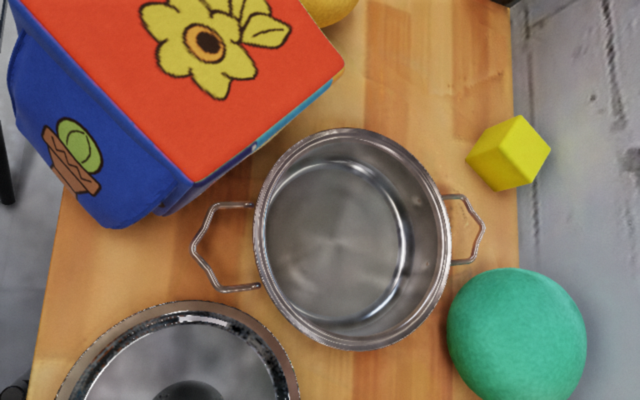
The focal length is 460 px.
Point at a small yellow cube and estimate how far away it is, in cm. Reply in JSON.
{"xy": [514, 138], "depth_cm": 25.7}
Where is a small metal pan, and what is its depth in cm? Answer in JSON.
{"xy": [348, 236], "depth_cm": 23.6}
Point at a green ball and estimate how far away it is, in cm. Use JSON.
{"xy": [507, 349], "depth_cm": 20.8}
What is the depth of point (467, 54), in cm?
29.5
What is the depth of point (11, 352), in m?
0.643
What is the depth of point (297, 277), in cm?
22.1
